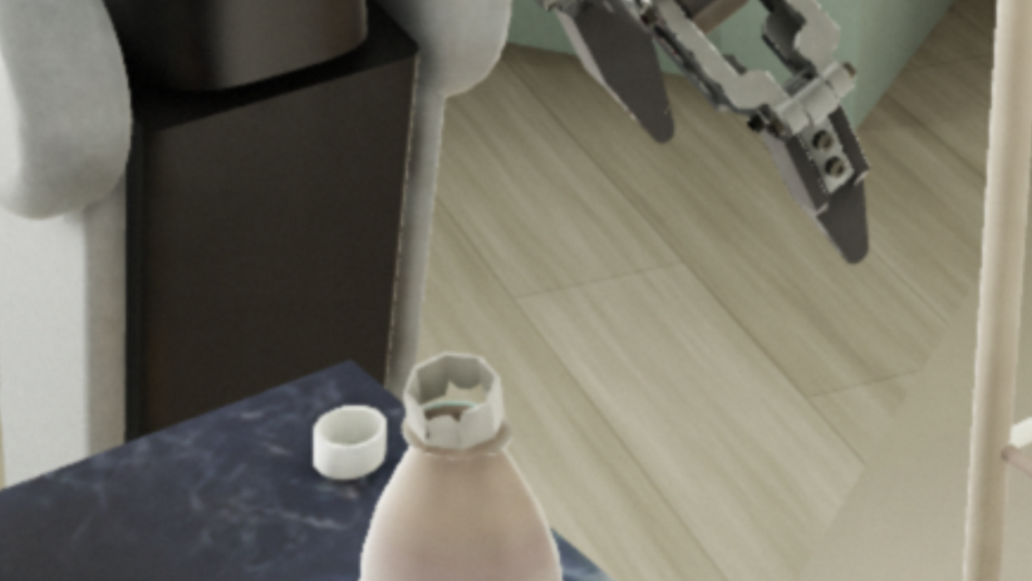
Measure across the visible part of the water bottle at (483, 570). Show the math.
Physical size ≈ 6.4 cm
Endpoints: (361, 570), (561, 570)
Size in the image = 561 − 361 = 200 px
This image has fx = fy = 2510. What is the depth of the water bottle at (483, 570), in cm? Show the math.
Distance from the camera = focal length × physical size / size in the image = 2510 × 6.4 / 200 = 80.3 cm
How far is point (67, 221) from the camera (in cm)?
123.3
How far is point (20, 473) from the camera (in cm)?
141.5
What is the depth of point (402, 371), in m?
1.421
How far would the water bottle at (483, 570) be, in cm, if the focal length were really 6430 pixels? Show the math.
Distance from the camera = focal length × physical size / size in the image = 6430 × 6.4 / 200 = 205.8 cm
